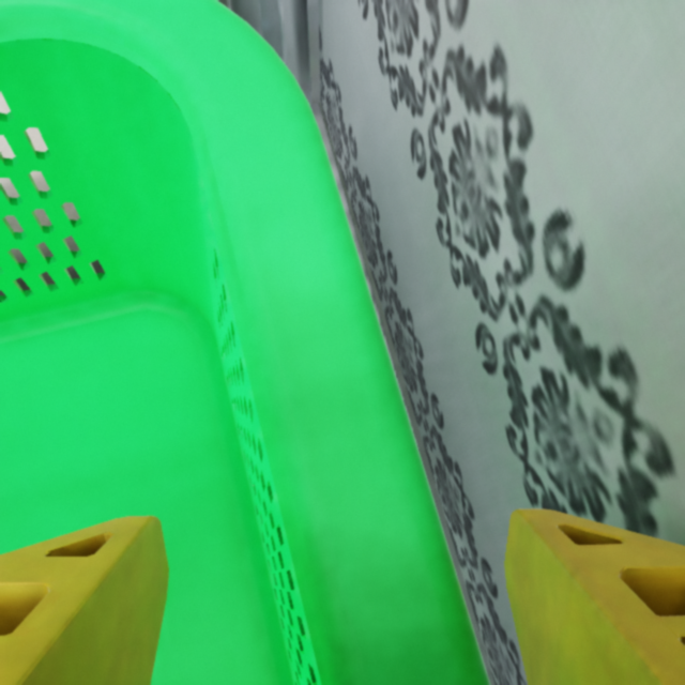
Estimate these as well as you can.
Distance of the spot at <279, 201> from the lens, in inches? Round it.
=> 4
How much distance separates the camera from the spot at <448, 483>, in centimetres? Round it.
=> 25
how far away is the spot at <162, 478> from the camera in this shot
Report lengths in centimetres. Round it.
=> 19
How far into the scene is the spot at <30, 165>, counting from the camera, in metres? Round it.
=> 0.15
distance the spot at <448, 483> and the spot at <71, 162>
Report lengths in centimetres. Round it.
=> 17
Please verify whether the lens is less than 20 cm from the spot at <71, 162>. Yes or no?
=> yes
